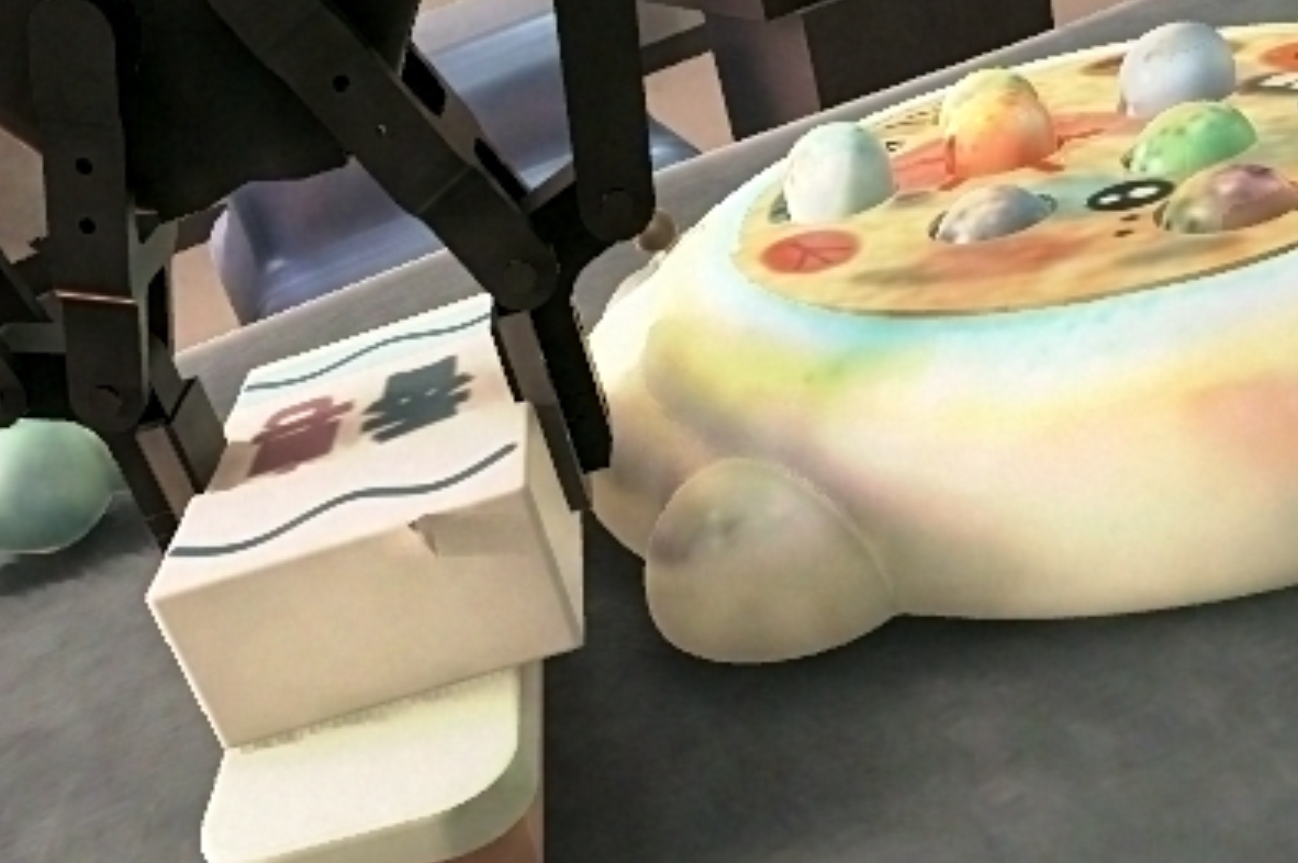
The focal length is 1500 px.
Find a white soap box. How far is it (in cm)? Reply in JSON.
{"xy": [301, 581], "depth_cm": 22.7}
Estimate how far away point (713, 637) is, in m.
0.268
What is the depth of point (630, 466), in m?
0.301
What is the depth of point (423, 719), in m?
0.234
